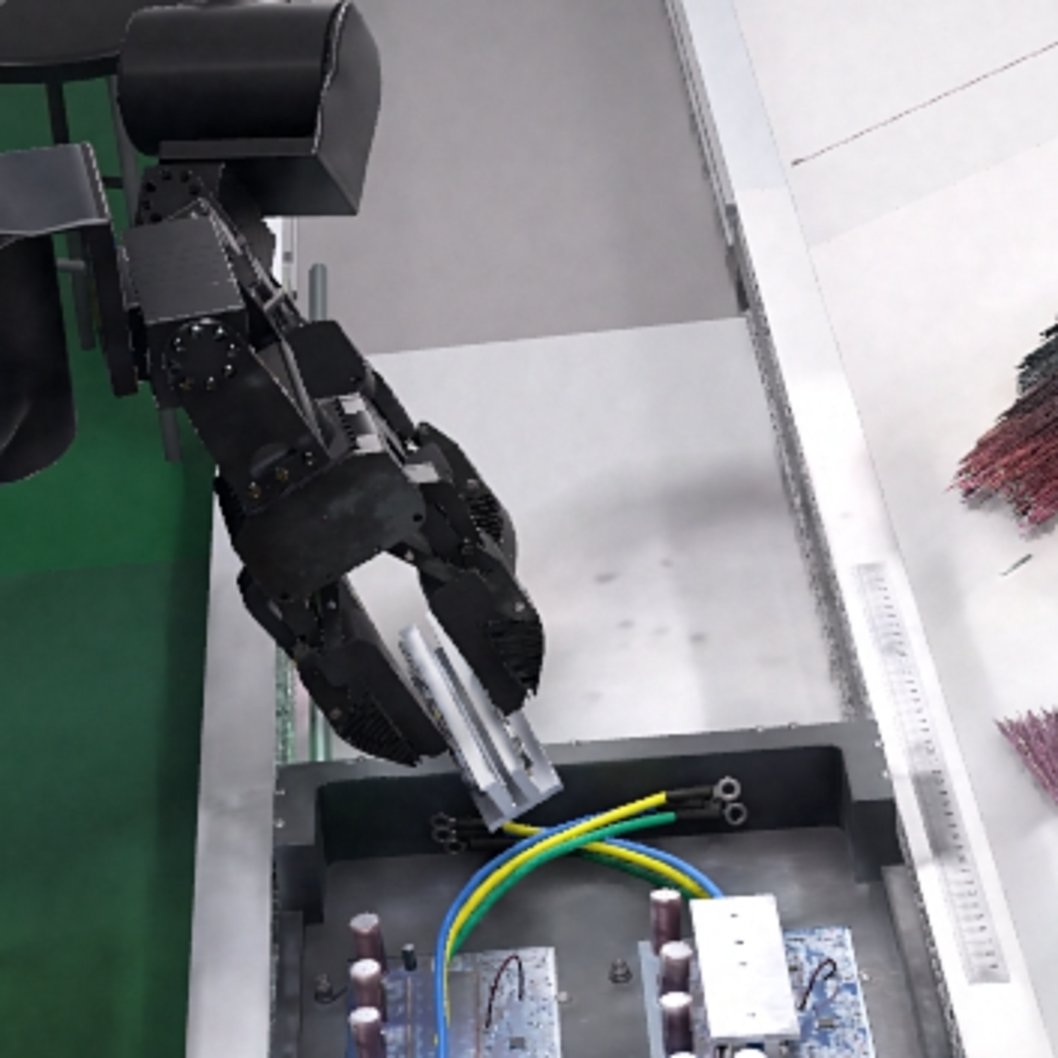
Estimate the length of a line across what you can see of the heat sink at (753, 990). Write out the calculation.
Physical span ≈ 3.8 cm
Edges: (704, 998), (790, 985)
Span in the image = √((790 - 704)² + (998 - 985)²) = 87 px
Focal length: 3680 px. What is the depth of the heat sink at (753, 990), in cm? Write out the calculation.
Distance from the camera = focal length · physical span / span in the image = 3680 · 3.8 / 87 = 160.7 cm
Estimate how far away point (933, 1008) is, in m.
1.619
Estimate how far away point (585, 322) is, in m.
2.606
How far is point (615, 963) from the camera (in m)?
1.685
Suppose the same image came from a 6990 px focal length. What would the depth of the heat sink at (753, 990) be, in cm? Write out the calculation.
Distance from the camera = focal length · physical span / span in the image = 6990 · 3.8 / 87 = 305.3 cm
